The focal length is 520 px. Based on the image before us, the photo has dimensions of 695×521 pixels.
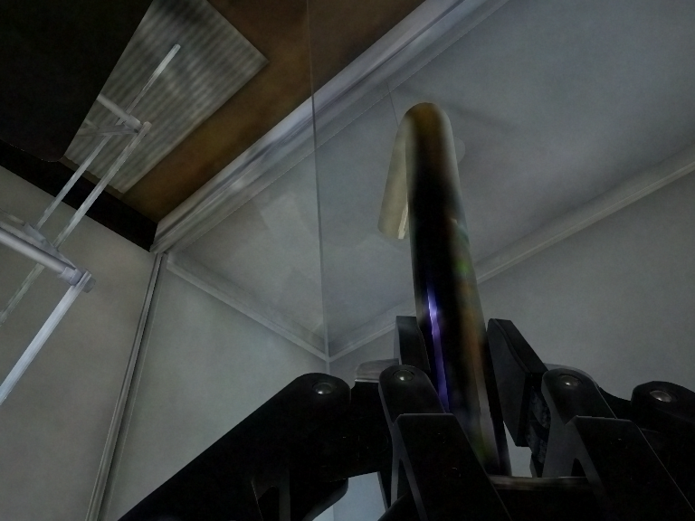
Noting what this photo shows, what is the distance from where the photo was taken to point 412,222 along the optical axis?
19.0cm

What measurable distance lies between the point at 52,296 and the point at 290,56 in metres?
0.74

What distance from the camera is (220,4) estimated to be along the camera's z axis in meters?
1.09

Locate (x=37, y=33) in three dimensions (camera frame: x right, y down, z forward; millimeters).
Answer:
(-224, -164, 379)

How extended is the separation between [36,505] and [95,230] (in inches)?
25.76

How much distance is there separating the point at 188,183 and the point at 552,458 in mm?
1402

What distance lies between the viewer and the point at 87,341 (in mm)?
1152

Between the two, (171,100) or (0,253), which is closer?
(0,253)

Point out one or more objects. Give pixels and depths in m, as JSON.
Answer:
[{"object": "drying rack", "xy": [63, 268], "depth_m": 0.634}]

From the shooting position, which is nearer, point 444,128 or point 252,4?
point 444,128

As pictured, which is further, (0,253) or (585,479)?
(0,253)

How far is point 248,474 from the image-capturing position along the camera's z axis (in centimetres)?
8.9

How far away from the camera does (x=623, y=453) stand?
8.9cm

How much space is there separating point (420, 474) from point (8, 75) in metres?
0.45

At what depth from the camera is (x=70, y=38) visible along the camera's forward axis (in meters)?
0.38

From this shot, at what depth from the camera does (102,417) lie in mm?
1094

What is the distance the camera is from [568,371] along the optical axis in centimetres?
12.6

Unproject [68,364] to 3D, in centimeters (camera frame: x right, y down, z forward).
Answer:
(-58.1, 21.6, 109.2)
